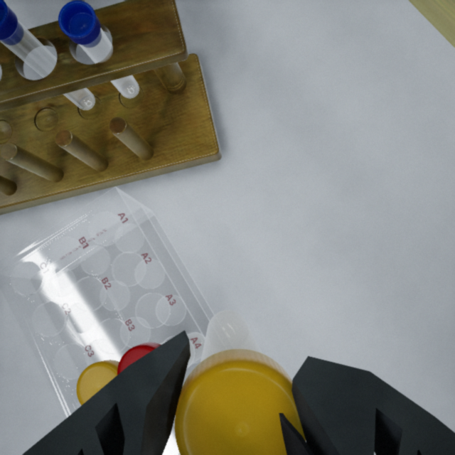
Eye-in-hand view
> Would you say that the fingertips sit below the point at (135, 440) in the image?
no
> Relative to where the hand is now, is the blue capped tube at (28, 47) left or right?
left
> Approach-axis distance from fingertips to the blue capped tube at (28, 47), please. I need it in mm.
approximately 203 mm
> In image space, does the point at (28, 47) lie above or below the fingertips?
above
